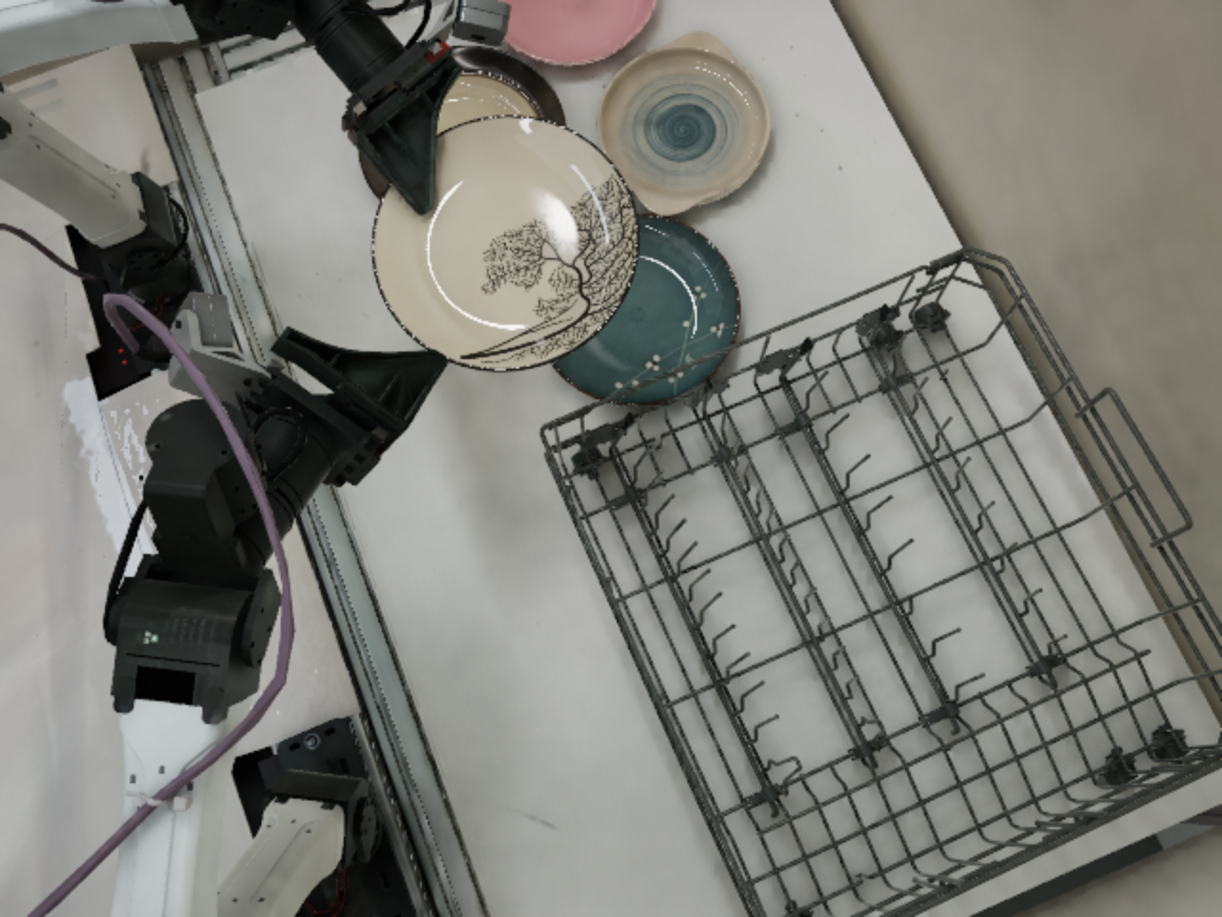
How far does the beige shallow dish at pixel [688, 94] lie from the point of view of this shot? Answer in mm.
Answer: About 1325 mm.
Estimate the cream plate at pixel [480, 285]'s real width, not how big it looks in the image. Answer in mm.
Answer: About 215 mm.
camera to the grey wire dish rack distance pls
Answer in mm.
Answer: About 1098 mm.
